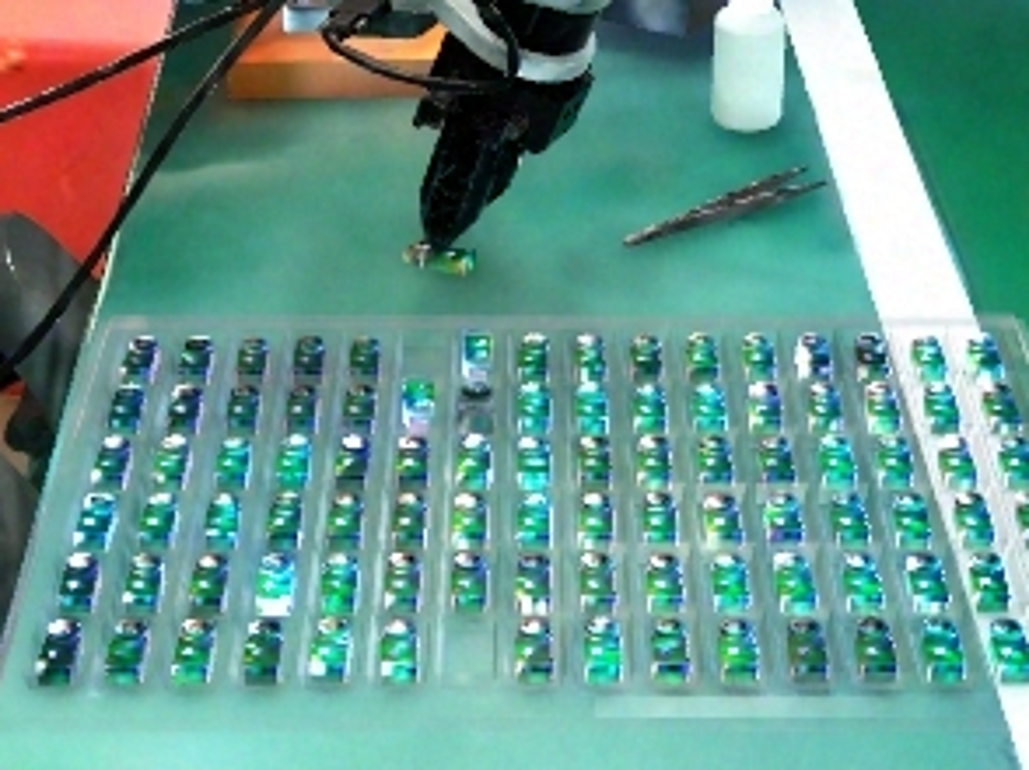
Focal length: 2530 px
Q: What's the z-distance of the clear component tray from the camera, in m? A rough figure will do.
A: It's roughly 0.9 metres from the lens.
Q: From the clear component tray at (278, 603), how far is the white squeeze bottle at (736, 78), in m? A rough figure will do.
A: Close to 0.5 metres.
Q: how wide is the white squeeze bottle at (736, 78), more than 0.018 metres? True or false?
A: True
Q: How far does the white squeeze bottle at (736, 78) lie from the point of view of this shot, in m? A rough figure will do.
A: It's roughly 1.3 metres from the lens.
